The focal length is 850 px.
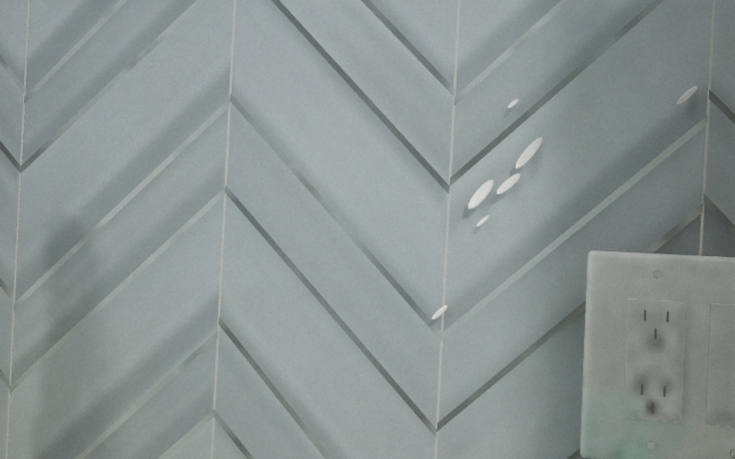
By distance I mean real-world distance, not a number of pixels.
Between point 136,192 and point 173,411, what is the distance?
0.15 meters

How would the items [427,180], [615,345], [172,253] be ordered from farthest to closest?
[172,253] → [427,180] → [615,345]

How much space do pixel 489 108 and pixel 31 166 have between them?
31.5 cm

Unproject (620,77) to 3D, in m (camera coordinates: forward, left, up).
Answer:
(0.498, -0.149, 0.089)

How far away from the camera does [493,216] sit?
0.51 meters

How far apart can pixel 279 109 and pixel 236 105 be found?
0.097ft

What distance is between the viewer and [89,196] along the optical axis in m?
0.57

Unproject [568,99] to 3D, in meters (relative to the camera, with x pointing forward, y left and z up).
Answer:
(0.505, -0.120, 0.077)

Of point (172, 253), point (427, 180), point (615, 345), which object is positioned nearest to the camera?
point (615, 345)

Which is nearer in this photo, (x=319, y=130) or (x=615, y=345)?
(x=615, y=345)

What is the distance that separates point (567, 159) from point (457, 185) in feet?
0.22

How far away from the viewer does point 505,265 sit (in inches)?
20.16

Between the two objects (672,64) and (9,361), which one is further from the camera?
(9,361)

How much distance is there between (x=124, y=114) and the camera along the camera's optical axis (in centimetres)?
56.9

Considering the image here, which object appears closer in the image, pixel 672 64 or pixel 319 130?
pixel 672 64

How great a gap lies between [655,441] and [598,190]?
148 mm

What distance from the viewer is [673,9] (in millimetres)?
492

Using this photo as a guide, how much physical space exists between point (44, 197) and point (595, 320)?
0.37 meters

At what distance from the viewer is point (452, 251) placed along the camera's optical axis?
51.9 cm

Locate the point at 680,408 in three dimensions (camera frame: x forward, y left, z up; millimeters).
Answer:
(482, -178, -102)

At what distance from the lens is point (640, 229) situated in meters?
0.49

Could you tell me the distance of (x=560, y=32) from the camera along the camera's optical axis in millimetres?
506

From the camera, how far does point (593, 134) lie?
501 mm
